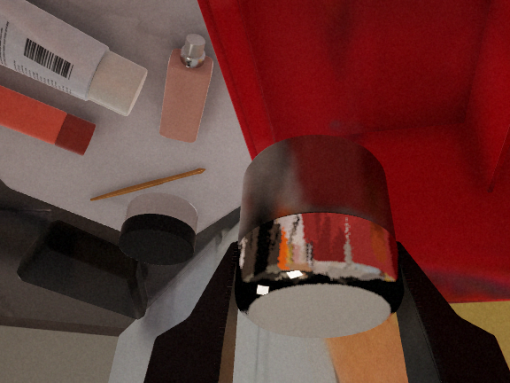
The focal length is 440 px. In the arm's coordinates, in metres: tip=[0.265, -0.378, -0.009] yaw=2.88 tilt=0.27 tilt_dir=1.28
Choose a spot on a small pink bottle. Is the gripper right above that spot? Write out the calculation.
Small pink bottle: pixel (182, 100)
Going straight down, the gripper lands at: (312, 187)
Error right in the image ≈ -0.092 m
Error up in the image ≈ -0.137 m (measured parallel to the ground, though from here the point appears above the landing spot)
Image right, in the arm's axes = (cos(yaw), sin(yaw)) = (cos(2.88), sin(2.88)) = (-0.966, 0.259)
Image up, in the arm's axes = (-sin(yaw), cos(yaw)) = (-0.259, -0.966)
Move = error right · image right + error up · image up = -0.092 · (-0.966, 0.259) + (-0.137) · (-0.259, -0.966) = (0.124, 0.109) m
Target = tip + move = (0.265, -0.378) + (0.124, 0.109) = (0.389, -0.269) m
Length of the move = √(0.124² + 0.109²) = 0.165 m
Lined up (within 0.02 m)? 0.165 ≥ 0.02, so no
